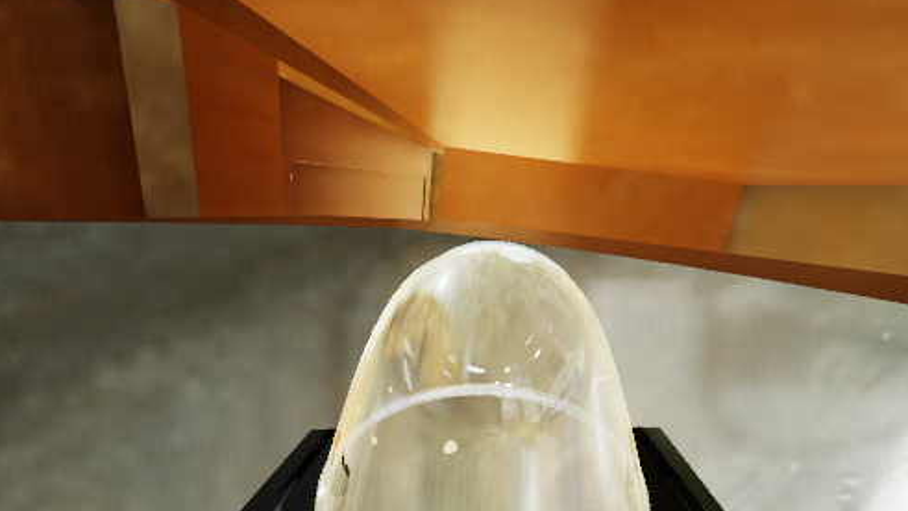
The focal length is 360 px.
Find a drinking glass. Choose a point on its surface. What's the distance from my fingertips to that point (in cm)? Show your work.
Where the fingertips would meet: pixel (486, 449), depth ≈ 9.6 cm
Drinking glass: pixel (487, 450), depth ≈ 14.5 cm
Forward = object depth - fingertip depth = 14.5 - 9.6 = 4.9 cm
Right of the fingertips ≈ -0.1 cm
Down from the fingertips ≈ 2.4 cm
Distance = √(forward² + right² + down²) = √(4.9² + (-0.1)² + 2.4²) = 5.5 cm
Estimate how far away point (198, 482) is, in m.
0.100
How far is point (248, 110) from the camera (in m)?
0.155
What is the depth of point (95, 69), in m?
0.114
